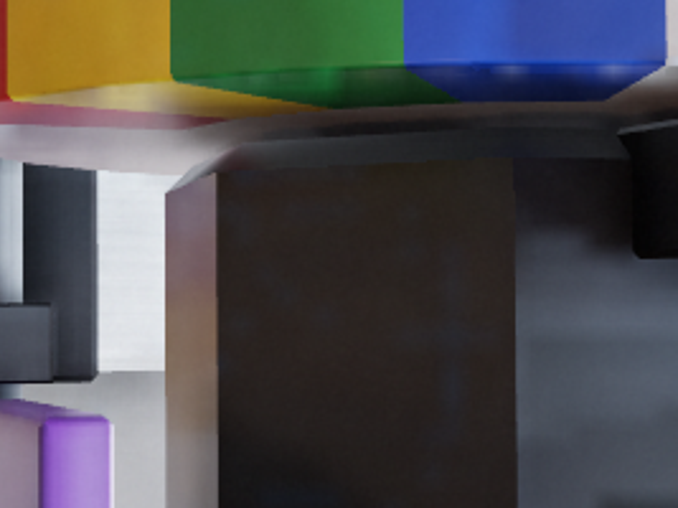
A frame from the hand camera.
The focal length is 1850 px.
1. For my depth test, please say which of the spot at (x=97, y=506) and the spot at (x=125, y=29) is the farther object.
the spot at (x=97, y=506)
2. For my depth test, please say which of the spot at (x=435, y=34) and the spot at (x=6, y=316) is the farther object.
the spot at (x=6, y=316)
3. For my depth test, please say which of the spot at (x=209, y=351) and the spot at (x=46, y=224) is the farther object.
the spot at (x=46, y=224)
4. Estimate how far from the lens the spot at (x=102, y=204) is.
262 mm
